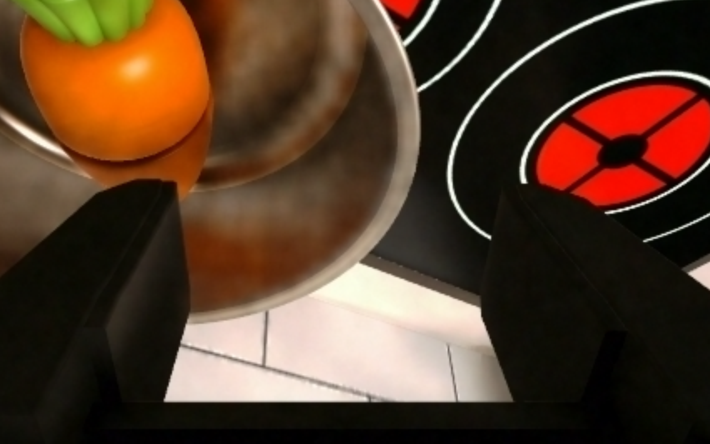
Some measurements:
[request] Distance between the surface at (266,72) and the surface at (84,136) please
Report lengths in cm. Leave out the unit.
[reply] 5.5
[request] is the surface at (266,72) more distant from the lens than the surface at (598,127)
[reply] nope
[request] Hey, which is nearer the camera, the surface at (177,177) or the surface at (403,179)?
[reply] surface at (403,179)
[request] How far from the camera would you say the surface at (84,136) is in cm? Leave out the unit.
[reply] 10.8
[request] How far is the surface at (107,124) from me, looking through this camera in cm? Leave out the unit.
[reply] 10.5
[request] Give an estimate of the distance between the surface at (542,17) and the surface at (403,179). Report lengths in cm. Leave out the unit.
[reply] 6.6
